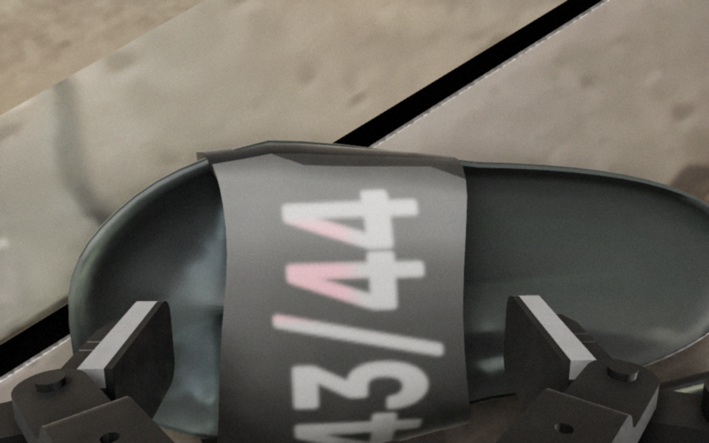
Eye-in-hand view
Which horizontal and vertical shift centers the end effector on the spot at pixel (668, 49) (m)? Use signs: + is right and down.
[0.130, -0.073]
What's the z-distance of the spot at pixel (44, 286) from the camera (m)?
0.197
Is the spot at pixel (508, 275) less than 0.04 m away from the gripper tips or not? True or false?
False
